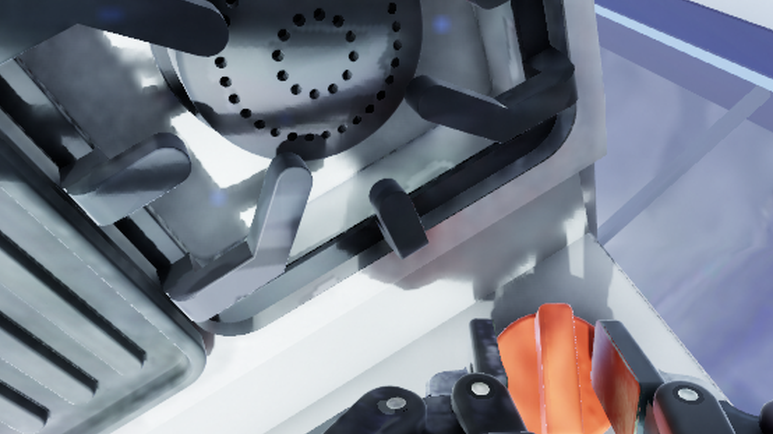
[request] How much space is there between your fingertips and the surface at 676,369?
A: 49 millimetres B: 30 millimetres
[reply] A
[request] Please report the left/right offset of the surface at 363,335 from the gripper.
A: right by 55 millimetres B: left by 55 millimetres
[reply] B
[request] Is the surface at 438,330 beyond where the jaws end up after a 10 millimetres advance along their pointing direction?
A: Yes B: No
[reply] A
[request] How far left or right of the fingertips is the surface at 438,330?
A: left by 30 millimetres B: right by 30 millimetres
[reply] A
[request] How much farther forward along the tool axis is the surface at 363,335 than the fingertips?
[reply] 14 millimetres
